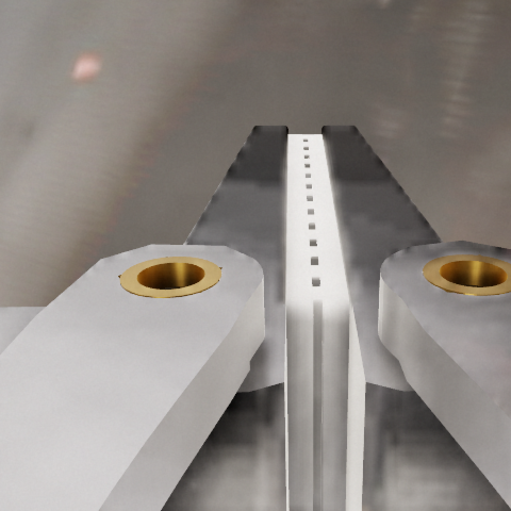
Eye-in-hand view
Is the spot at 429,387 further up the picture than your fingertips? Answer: No.
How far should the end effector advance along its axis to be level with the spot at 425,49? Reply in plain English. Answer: The remaining forward travel before the fingers are even with the spot at 425,49 is 6.6 centimetres.
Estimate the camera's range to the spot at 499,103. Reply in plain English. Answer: The depth of the spot at 499,103 is 15.2 centimetres.
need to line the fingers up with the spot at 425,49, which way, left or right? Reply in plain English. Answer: In this image, the spot at 425,49 sits on the gripper's right.
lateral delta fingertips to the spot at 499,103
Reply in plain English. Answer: The side offset from the fingertips to the spot at 499,103 works out to 4.0 centimetres to the right.
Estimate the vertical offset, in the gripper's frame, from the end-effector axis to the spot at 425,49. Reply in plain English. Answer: Relative to where the jaws point in the wrist view, the spot at 425,49 is 1.4 centimetres up.
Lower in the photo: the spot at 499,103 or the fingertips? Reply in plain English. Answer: In the photo, the fingertips appear lower than the spot at 499,103.
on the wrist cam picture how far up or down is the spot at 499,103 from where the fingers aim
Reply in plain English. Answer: Seen from the wrist camera, the spot at 499,103 sits off the gripper axis vertically, at 0.5 centimetres up.
